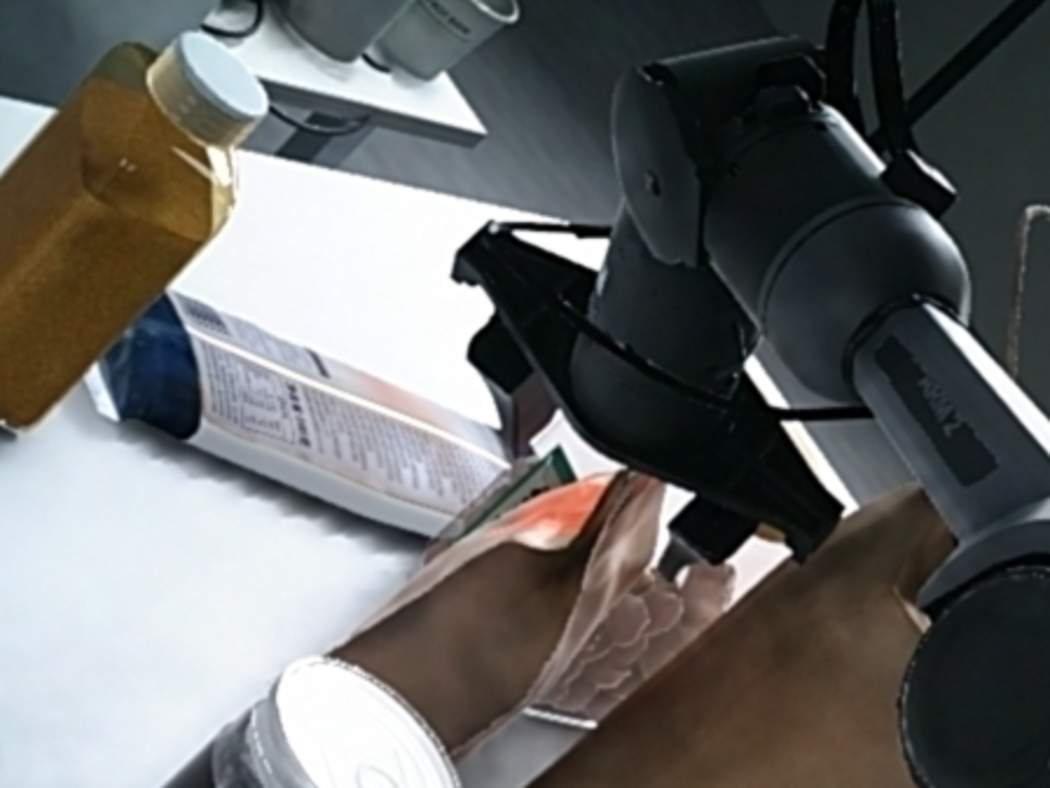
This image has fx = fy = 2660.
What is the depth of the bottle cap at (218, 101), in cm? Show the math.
Physical size ~ 4.1 cm
Edges: (163, 53), (252, 130)
Apparent size = sqrt((252 - 163)**2 + (130 - 53)**2) = 118 px
Depth = focal length * physical size / apparent size = 2660 * 4.1 / 118 = 92.4 cm
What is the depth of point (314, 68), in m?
1.819
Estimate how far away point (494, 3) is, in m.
1.968
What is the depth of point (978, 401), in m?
0.686
